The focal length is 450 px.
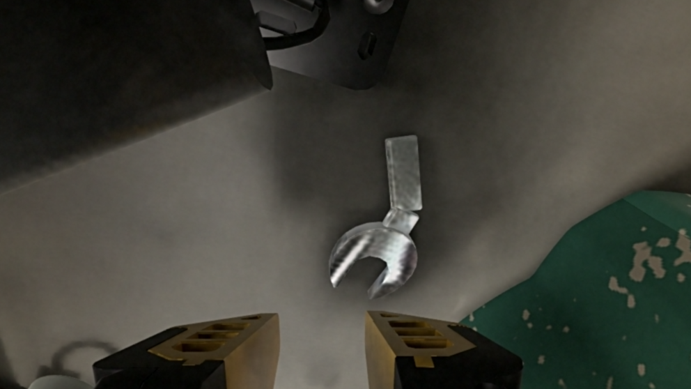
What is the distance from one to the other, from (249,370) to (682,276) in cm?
18.2

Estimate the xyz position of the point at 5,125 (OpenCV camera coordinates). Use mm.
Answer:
(-36, -7, 47)

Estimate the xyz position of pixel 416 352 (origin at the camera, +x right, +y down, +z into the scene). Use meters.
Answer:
(0.015, 0.033, 0.094)

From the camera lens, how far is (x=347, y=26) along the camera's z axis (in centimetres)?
16.8

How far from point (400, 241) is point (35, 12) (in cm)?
19.6

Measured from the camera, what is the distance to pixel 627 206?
23.7 centimetres

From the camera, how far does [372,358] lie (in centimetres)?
13.2

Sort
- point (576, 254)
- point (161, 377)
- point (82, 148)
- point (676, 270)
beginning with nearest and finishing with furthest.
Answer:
point (82, 148) → point (161, 377) → point (676, 270) → point (576, 254)

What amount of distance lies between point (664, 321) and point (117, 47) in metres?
0.214

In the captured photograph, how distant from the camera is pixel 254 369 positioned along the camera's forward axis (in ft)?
0.382

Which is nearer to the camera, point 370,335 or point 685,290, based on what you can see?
point 370,335

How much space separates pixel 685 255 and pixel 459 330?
0.467 feet

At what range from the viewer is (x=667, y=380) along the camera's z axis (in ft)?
0.558

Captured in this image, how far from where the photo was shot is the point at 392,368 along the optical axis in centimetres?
9.5

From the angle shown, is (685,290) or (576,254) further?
(576,254)

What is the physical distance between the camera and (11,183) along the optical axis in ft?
0.196

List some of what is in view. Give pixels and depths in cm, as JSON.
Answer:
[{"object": "loose steel spanner", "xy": [346, 251], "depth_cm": 22.0}]

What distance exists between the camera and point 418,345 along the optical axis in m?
0.108
